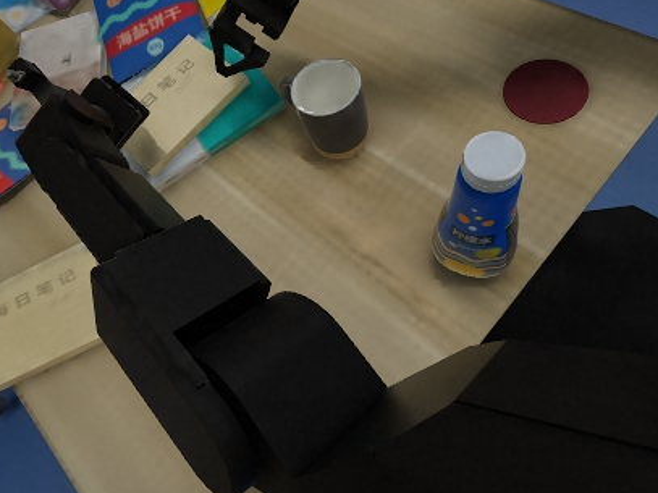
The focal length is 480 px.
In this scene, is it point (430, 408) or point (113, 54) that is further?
point (113, 54)

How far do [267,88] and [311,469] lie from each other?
1.729 feet

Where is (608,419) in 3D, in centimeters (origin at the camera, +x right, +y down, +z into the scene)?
(8.0, 5.0, 15.6)

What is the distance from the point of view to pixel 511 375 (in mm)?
189

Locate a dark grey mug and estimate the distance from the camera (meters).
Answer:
(327,91), 0.599 meters

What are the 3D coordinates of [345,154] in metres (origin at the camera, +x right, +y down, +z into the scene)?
(0.015, -0.117, 0.608)

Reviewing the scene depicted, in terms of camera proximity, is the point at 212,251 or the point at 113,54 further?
the point at 113,54

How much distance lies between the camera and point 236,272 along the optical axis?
334mm

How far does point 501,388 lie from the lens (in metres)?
0.183

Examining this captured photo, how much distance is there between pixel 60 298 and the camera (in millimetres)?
601

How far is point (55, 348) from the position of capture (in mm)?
579

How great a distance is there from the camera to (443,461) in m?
0.180

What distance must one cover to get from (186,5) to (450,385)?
73.9 cm

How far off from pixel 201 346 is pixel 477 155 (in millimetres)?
231

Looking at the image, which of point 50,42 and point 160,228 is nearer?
point 160,228

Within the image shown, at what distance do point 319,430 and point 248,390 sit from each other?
0.152 feet

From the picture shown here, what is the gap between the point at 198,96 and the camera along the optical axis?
2.137 ft

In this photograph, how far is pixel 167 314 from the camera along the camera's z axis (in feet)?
0.973
